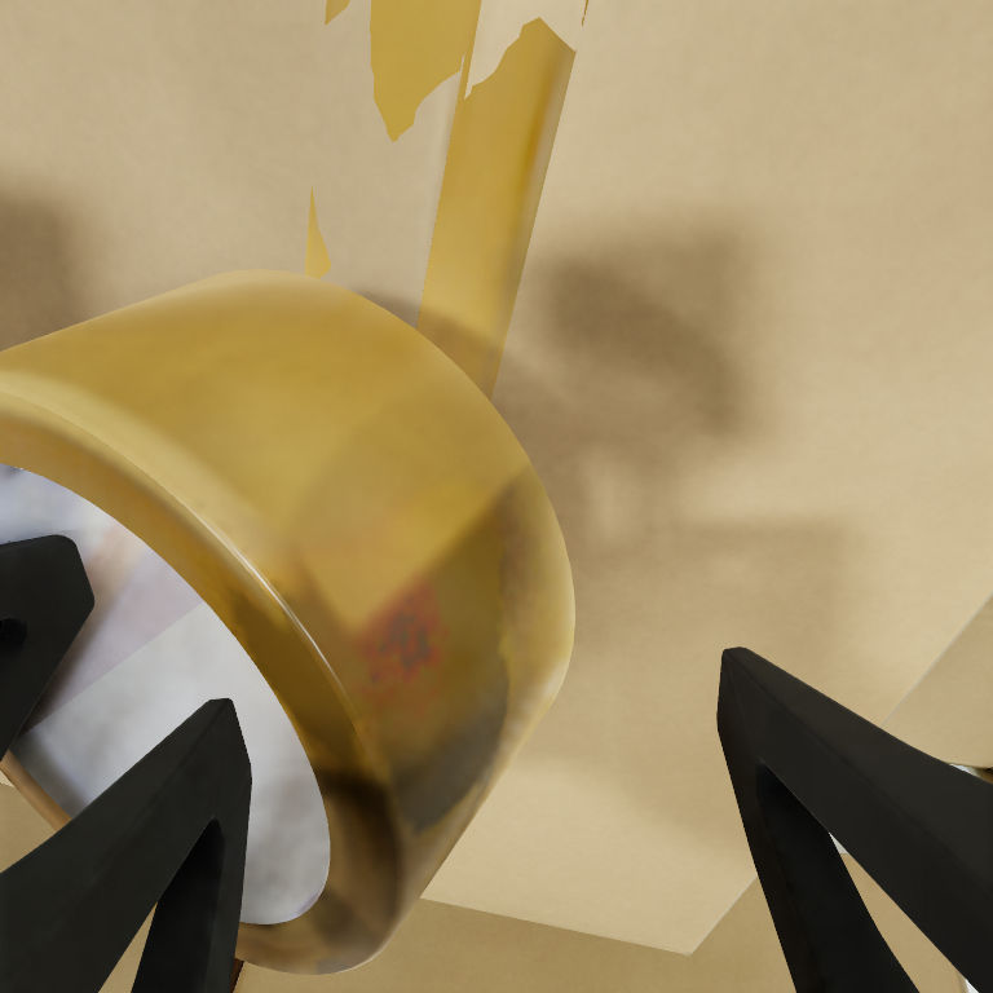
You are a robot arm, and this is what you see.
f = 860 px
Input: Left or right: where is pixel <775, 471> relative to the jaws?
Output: Right.
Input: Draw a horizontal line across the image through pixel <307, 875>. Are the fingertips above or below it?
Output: Above.
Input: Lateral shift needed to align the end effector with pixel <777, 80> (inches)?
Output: Right by 2.2 inches.
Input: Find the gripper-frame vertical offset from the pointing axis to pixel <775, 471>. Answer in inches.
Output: Down by 0.4 inches.
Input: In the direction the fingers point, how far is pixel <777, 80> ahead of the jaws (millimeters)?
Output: Approx. 72 millimeters.
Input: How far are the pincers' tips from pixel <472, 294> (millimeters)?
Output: Approx. 93 millimeters.
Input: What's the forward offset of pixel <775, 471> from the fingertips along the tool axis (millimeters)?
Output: Approx. 82 millimeters.
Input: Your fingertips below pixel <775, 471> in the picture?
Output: Yes.
